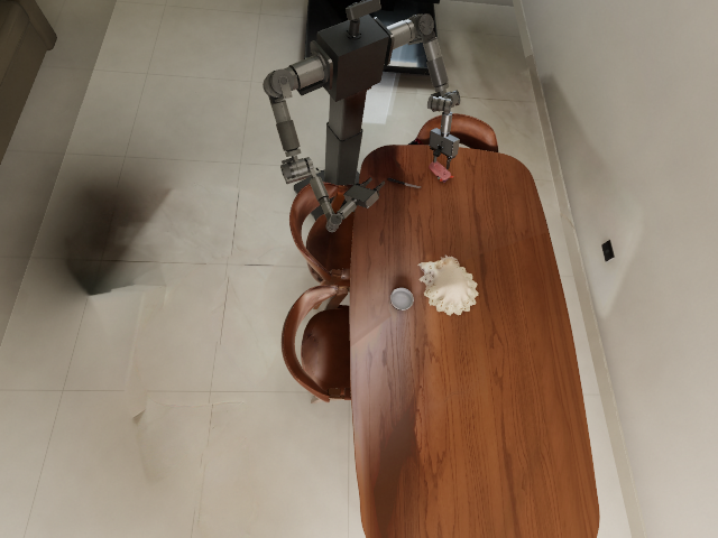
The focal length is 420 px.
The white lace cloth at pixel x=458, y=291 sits 2.0 m from the camera.
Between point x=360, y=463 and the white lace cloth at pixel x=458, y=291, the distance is 0.9 m.
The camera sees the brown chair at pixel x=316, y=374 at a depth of 2.1 m.
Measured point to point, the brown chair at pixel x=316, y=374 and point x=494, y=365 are 0.9 m apart.
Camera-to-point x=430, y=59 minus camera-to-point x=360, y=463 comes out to 0.3 m.
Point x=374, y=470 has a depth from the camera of 1.7 m.
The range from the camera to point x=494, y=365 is 1.9 m.
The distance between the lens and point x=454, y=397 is 1.8 m.
